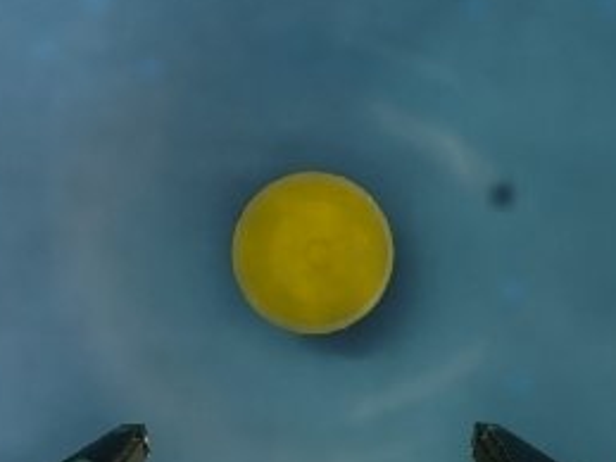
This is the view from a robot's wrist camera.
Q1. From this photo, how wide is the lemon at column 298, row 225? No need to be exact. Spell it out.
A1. Three centimetres.

